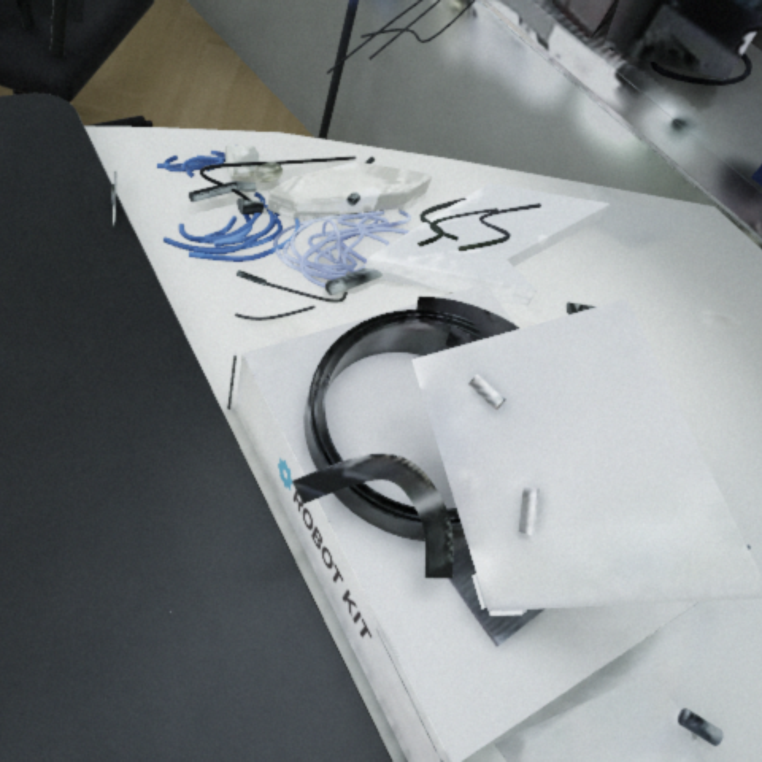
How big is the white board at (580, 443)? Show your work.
Physical size ≈ 23.4 cm
Edges: (543, 322), (629, 604)
Size in the image = √((629 − 543)² + (604 − 322)²) = 295 px
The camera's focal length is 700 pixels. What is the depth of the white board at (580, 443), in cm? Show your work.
Distance = focal length × physical size / size in the image = 700 × 23.4 / 295 = 55.5 cm
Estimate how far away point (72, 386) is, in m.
0.74
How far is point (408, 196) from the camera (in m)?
1.04
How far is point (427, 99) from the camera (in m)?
1.78
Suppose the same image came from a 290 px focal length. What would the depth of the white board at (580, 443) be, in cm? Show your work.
Distance = focal length × physical size / size in the image = 290 × 23.4 / 295 = 23.0 cm
